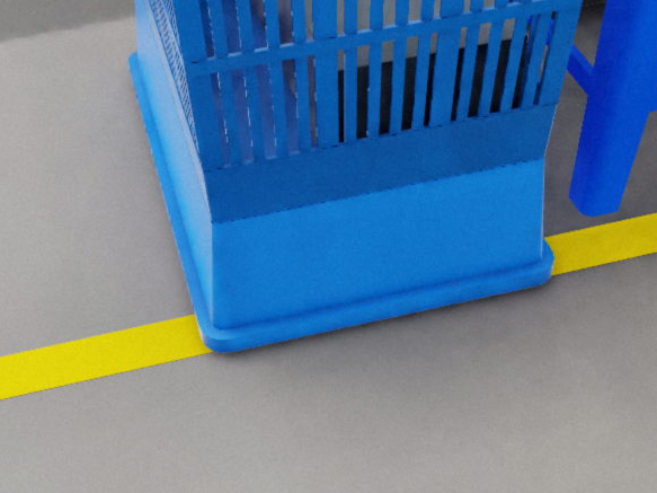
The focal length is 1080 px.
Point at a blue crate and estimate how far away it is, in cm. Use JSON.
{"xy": [194, 29], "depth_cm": 93.5}
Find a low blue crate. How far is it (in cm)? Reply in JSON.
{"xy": [334, 261], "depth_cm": 117.4}
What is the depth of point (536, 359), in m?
1.179
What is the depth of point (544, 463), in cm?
108.3
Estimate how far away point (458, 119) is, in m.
1.084
